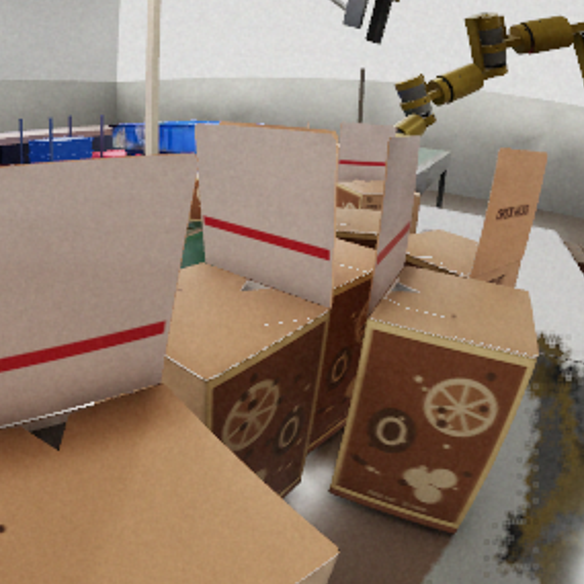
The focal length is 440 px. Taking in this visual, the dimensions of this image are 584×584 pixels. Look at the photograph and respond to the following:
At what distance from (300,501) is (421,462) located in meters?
0.065

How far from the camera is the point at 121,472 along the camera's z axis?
0.282ft

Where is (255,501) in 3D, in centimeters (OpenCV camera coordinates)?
(-0.6, 4.4, 8.5)

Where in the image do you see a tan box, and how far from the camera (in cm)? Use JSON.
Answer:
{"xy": [486, 353], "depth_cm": 15.5}

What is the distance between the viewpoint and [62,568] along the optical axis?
0.198ft

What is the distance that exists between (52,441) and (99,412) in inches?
0.58

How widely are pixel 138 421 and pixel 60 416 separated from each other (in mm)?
21

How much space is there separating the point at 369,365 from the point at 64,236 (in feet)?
0.444

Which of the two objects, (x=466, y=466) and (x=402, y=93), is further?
(x=402, y=93)

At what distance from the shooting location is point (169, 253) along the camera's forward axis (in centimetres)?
9.2

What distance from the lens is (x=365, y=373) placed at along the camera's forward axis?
0.180 m

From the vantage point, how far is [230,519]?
0.260 ft

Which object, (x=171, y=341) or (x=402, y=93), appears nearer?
(x=171, y=341)

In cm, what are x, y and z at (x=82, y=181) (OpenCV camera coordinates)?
(-3.6, -1.9, 6.8)

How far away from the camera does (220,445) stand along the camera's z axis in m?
0.100

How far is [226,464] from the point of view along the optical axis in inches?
3.69

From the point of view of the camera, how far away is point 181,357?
0.434ft

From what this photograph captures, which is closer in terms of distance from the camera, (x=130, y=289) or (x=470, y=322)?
(x=130, y=289)
